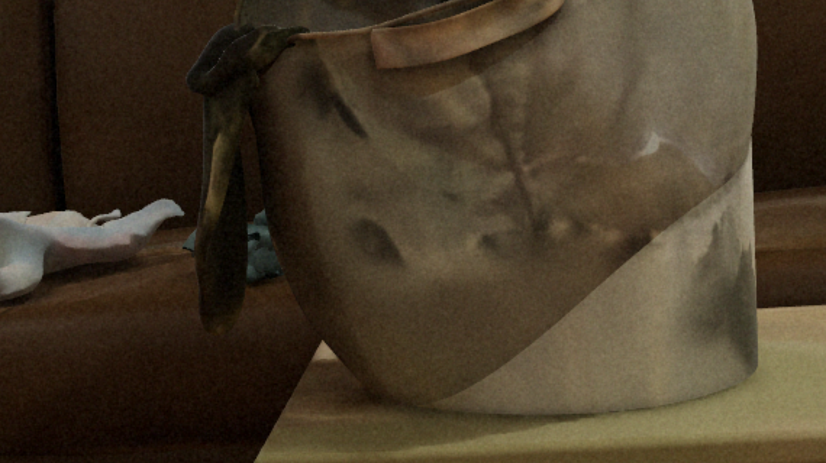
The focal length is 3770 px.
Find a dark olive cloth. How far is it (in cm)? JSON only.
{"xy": [249, 54], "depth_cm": 279.4}
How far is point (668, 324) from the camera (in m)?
2.899
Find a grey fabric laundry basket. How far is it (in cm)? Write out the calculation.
Location: (618, 217)
Opposite edges: (257, 151), (753, 117)
Apparent span = sqrt((753 - 257)^2 + (151 - 117)^2) = 497 px
Real span: about 38.8 cm
Distance from the camera = focal length * real span / apparent span = 3770 * 38.8 / 497 = 294.3 cm
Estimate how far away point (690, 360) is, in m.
2.917
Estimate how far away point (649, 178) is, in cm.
286.2
